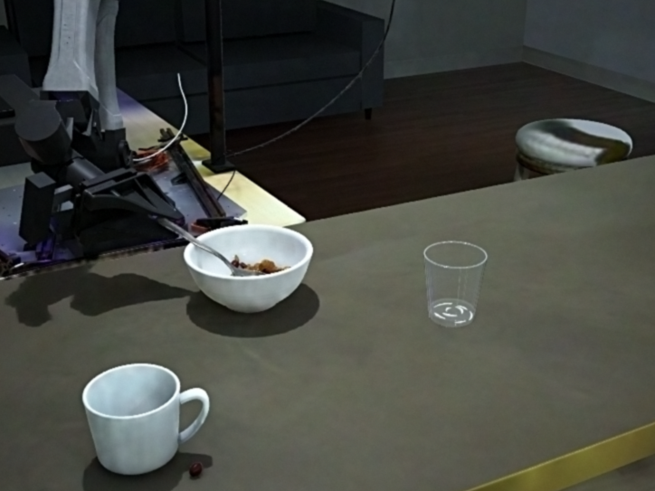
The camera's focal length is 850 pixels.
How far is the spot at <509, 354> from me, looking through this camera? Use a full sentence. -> The image puts the spot at <509, 354> at a depth of 0.997 metres.
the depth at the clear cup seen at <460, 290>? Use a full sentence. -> From the viewpoint of this photo, the clear cup seen at <460, 290> is 1.022 metres away.
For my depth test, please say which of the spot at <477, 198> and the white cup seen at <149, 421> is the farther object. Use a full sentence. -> Seen from the camera, of the spot at <477, 198> and the white cup seen at <149, 421> the further one is the spot at <477, 198>.
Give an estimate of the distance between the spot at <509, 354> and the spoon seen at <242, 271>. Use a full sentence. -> In the real scene, the spot at <509, 354> and the spoon seen at <242, 271> are separated by 0.355 metres, point to point.
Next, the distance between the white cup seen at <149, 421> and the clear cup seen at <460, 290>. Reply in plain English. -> Straight-line distance, the white cup seen at <149, 421> to the clear cup seen at <460, 290>: 0.419 metres.
